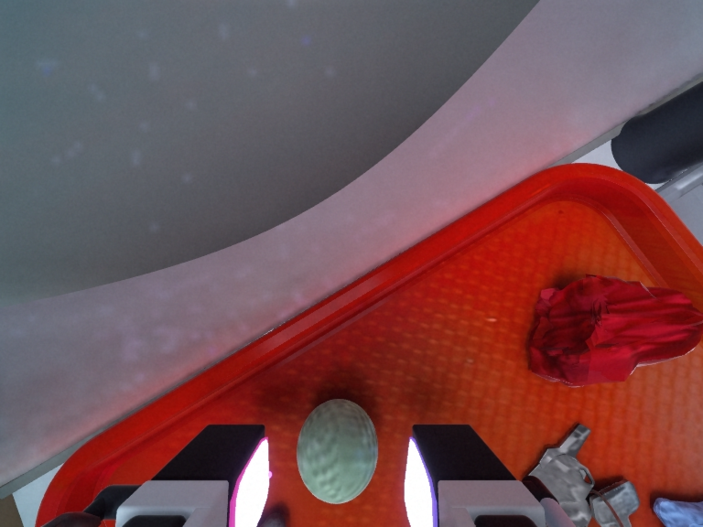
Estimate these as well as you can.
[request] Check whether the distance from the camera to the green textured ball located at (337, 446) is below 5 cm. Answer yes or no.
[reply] no
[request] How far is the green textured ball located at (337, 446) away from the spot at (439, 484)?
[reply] 4.8 cm
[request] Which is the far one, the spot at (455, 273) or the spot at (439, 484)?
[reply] the spot at (455, 273)
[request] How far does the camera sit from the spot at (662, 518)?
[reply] 12.6 cm
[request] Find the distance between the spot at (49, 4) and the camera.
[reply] 8.2 cm
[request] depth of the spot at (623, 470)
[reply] 13.5 cm
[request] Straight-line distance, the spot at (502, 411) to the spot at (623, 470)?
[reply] 7.7 cm
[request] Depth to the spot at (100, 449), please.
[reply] 12.1 cm
